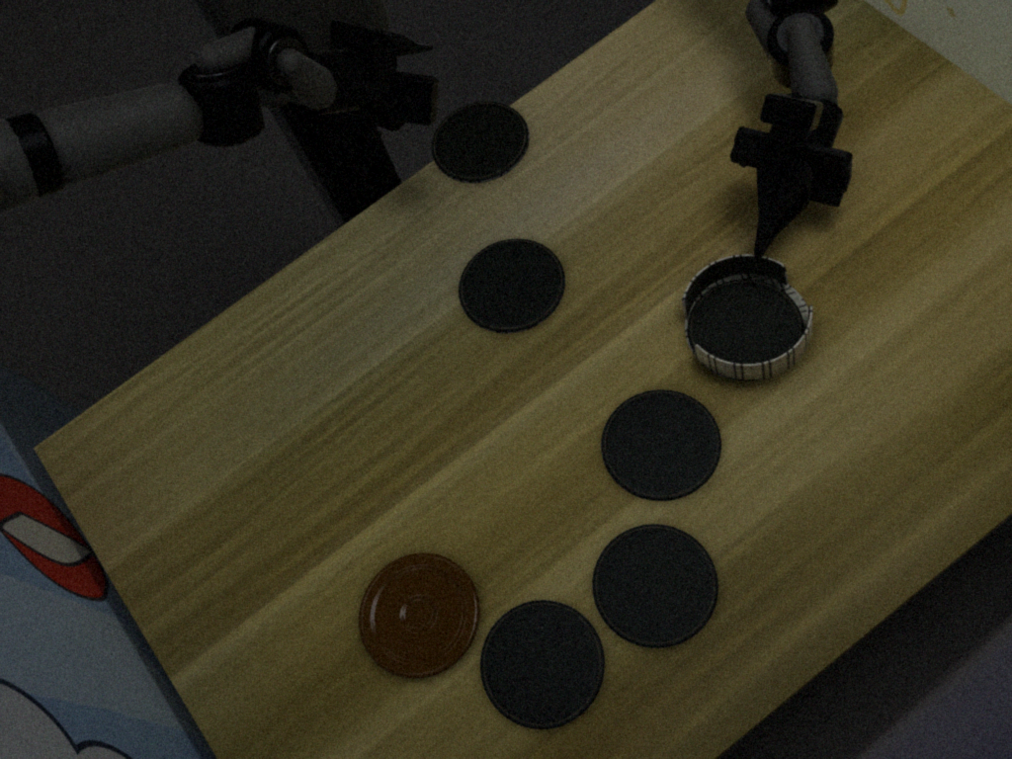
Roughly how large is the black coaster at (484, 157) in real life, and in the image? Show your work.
Physical span: about 10.6 cm
Edge pixels: (432, 142), (528, 142)
Span in the image = 528 - 432 = 96 px
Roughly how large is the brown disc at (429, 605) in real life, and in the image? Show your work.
Physical span: about 10.7 cm
Edge pixels: (374, 661), (464, 570)
Span in the image = sqrt((464 - 374)^2 + (661 - 570)^2) = 128 px
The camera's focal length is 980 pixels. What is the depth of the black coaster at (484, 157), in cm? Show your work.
Depth = focal length * physical span / span in the image = 980 * 10.6 / 96 = 108.2 cm
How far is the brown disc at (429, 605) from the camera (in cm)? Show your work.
Depth = focal length * physical span / span in the image = 980 * 10.7 / 128 = 81.9 cm
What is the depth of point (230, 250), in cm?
200.2
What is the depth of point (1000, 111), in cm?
95.8
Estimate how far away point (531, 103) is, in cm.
106.8
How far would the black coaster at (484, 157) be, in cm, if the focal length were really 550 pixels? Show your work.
Depth = focal length * physical span / span in the image = 550 * 10.6 / 96 = 60.7 cm
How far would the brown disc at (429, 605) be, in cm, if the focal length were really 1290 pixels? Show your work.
Depth = focal length * physical span / span in the image = 1290 * 10.7 / 128 = 107.8 cm
